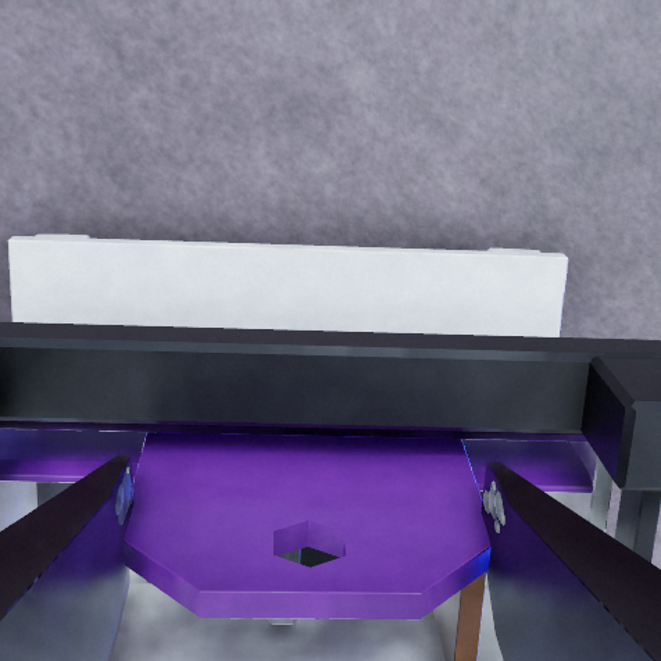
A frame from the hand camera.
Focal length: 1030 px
- Note to self: check how much farther pixel (306,261) is from the camera than pixel (657,628). (in cm) Number only.
= 8.7
- Is pixel (43,576) further away from the camera than pixel (82,208)? Answer yes or no.
= No.
- Estimate the distance from the camera to pixel (567,45). (in cm) Number only.
= 19.1
- the depth at pixel (471,97)? (in cm) Number only.
= 19.4
- Pixel (222,93) closer than 40 centimeters to the lens? Answer yes or no.
= Yes.
